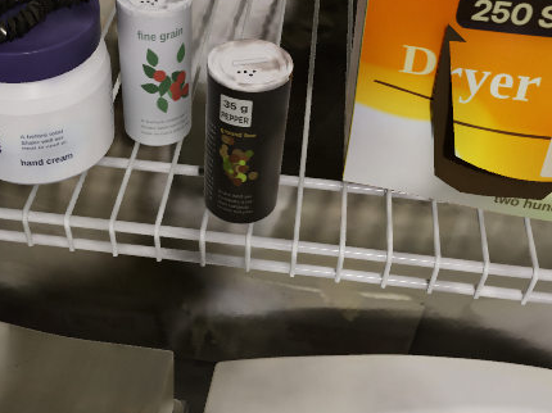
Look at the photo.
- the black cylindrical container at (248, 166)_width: 4 cm
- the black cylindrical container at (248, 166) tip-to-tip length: 10 cm
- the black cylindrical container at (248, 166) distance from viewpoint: 39 cm
